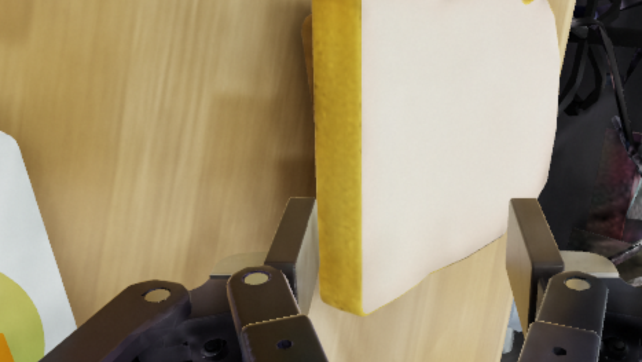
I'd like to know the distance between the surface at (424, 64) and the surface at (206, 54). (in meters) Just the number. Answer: 0.067
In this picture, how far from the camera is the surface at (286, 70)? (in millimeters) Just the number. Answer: 228
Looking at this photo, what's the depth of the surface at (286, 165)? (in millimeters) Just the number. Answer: 237
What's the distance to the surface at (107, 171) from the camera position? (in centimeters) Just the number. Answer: 19.1
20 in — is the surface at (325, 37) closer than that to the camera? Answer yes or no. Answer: Yes.
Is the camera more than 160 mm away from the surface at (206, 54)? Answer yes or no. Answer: Yes.
